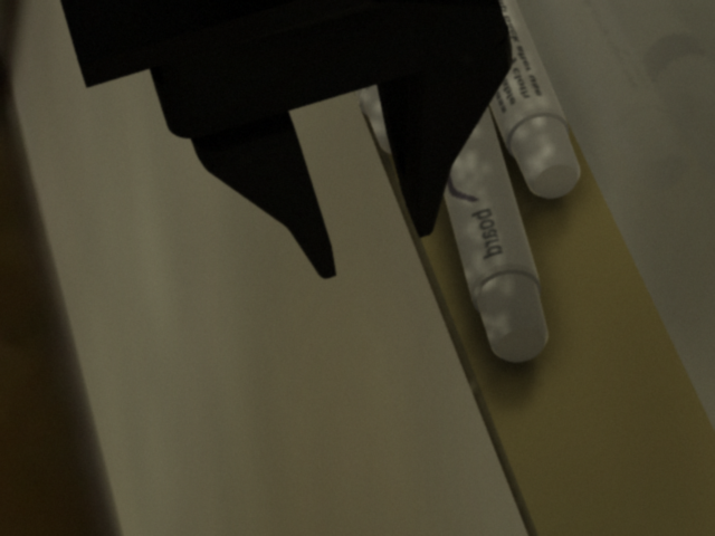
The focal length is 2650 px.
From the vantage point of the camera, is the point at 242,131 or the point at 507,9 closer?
the point at 242,131

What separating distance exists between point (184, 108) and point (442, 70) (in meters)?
0.053

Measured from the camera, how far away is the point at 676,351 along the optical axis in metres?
0.672

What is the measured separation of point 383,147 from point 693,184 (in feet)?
0.310

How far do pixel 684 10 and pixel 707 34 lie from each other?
0.015 m

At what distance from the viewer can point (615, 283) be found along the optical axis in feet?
2.257

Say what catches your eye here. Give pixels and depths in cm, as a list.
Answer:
- white marker (487, 275): 66.2 cm

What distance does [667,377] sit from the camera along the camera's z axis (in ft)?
2.179

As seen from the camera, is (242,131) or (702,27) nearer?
(242,131)

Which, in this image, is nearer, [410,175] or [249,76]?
[249,76]

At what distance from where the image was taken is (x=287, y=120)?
53.3 cm

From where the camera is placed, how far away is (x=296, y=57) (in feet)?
1.724

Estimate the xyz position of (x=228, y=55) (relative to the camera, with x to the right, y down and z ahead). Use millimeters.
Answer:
(-25, -42, 519)

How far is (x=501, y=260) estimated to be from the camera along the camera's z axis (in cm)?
66.3

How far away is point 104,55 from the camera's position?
511mm

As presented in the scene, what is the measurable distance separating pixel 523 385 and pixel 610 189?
7.7 centimetres

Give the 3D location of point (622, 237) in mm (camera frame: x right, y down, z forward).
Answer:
(70, -8, 702)

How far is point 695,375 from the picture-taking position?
0.661m
